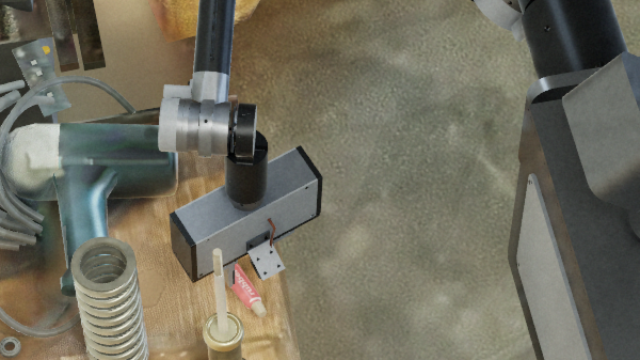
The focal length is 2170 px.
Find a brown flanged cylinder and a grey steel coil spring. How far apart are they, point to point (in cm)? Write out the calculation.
Brown flanged cylinder: pixel (226, 354), depth ≈ 216.3 cm
Grey steel coil spring: pixel (113, 311), depth ≈ 217.5 cm
Offset in the image plane ≈ 12.1 cm
Depth offset = 217.5 - 216.3 = 1.2 cm
Total distance = √(offset in the image plane² + depth offset²) = √(12.1² + 1.2²) = 12.2 cm
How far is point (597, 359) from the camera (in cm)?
192.7
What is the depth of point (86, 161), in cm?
236.4
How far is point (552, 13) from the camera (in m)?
2.159
